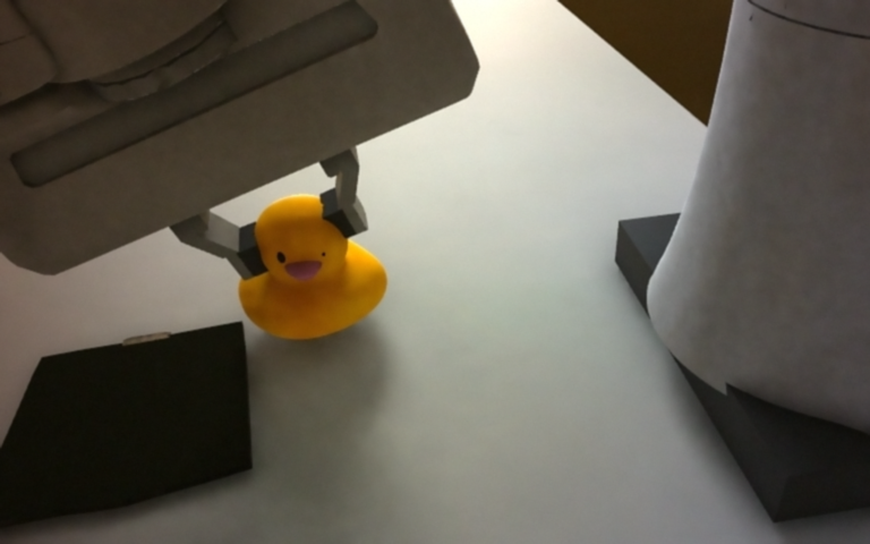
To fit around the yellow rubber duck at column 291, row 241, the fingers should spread 6.1 cm.
